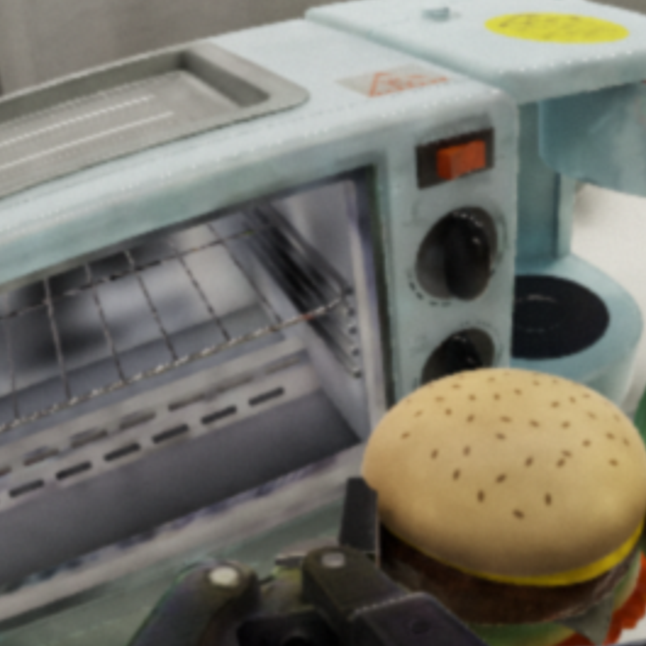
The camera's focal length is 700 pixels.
Which one is closer up, the spot at [527, 252] or the spot at [564, 530]? Tell me briefly.
Answer: Going with the spot at [564, 530].
what is the distance from camera to the spot at [1, 81] minus the distance to the spot at [120, 166]
(in m) Tell me briefly.
Answer: 0.862 m.
Estimate how far from the lens the spot at [283, 591] is. (in m) Tell me briefly.
Answer: Around 0.114 m.
What's the camera depth reading for the spot at [515, 98]? (in m) Tell me briefly.
Answer: 0.229 m from the camera.
Please report the distance between the lens and the spot at [18, 181]. (in m) Answer in a sentence.
Answer: I'd estimate 0.201 m.
What's the distance between the spot at [18, 181] and the spot at [564, 530]? (in m) Tell me briefly.
Answer: Roughly 0.182 m in a straight line.
